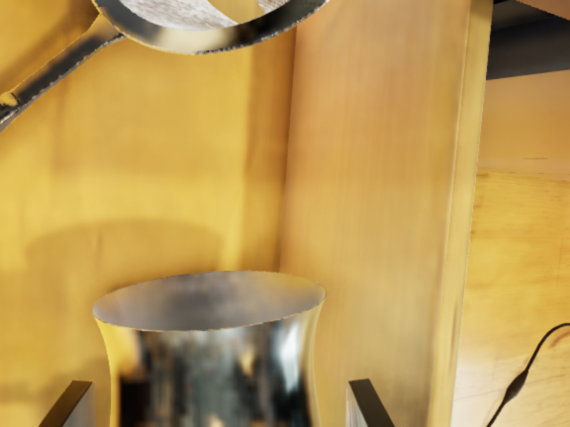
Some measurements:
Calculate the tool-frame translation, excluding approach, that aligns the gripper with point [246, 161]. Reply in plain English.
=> In the tool frame, pointing the fingers straight at point [246, 161] calls for a shift of 0.9 cm to the right and 7.8 cm up.
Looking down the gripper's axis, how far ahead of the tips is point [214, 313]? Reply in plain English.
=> Estimated 2.5 cm.
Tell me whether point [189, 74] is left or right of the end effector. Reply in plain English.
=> Looks like left.
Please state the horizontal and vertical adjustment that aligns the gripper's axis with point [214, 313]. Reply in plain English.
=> Move 0.4 cm to the left and 1.9 cm up.
